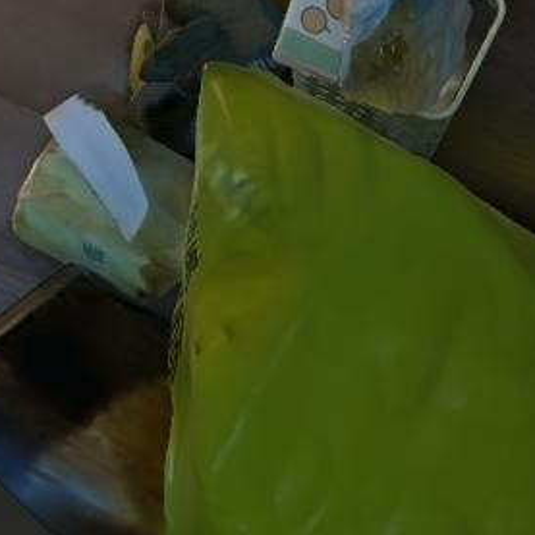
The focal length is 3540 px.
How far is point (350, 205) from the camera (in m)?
2.05
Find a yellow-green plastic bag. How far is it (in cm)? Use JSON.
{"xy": [410, 377], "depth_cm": 202.5}
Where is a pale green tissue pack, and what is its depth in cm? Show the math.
Location: (126, 217)
Edges: (74, 264), (146, 137)
Size in pixels = sqrt((146 - 74)^2 + (264 - 137)^2) = 146 px
Physical size ≈ 9.7 cm
Distance from the camera = focal length * physical size / size in pixels = 3540 * 9.7 / 146 = 235.2 cm
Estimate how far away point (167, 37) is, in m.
2.32
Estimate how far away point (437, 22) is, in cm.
220.7
